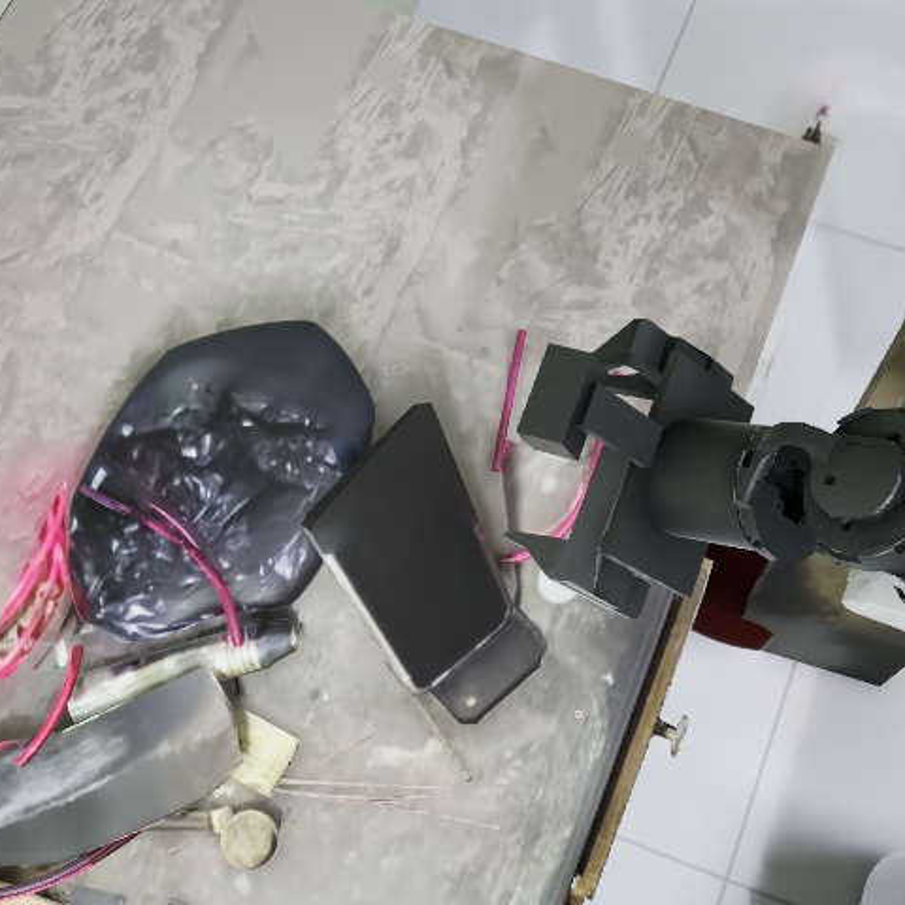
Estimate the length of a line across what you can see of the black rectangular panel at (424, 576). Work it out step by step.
Actual size ≈ 8.8 cm
Endpoints: (359, 618), (486, 538)
Size in the image = √((486 − 359)² + (618 − 538)²) = 150 px
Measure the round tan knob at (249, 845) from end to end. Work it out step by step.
Actual size ≈ 3.2 cm
Endpoints: (249, 810), (249, 869)
Size in the image = 869 − 810 = 59 px
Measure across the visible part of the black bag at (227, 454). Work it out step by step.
Actual size ≈ 21.2 cm
Endpoints: (151, 638), (284, 320)
Size in the image = √((284 − 151)² + (638 − 320)²) = 345 px
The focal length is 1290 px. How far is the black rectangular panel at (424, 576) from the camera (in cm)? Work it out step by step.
Depth = focal length × actual size / size in the image = 1290 × 8.8 / 150 = 75.7 cm
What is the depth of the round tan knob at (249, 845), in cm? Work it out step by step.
Depth = focal length × actual size / size in the image = 1290 × 3.2 / 59 = 70.0 cm
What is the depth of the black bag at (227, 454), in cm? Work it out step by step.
Depth = focal length × actual size / size in the image = 1290 × 21.2 / 345 = 79.3 cm
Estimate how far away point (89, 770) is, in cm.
73.0
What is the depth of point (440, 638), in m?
0.77
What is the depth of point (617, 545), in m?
0.59
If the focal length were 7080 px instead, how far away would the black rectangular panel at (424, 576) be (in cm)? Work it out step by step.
Depth = focal length × actual size / size in the image = 7080 × 8.8 / 150 = 415.4 cm
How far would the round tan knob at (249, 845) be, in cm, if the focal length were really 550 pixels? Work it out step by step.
Depth = focal length × actual size / size in the image = 550 × 3.2 / 59 = 29.8 cm
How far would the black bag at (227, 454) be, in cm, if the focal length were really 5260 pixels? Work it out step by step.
Depth = focal length × actual size / size in the image = 5260 × 21.2 / 345 = 323.2 cm
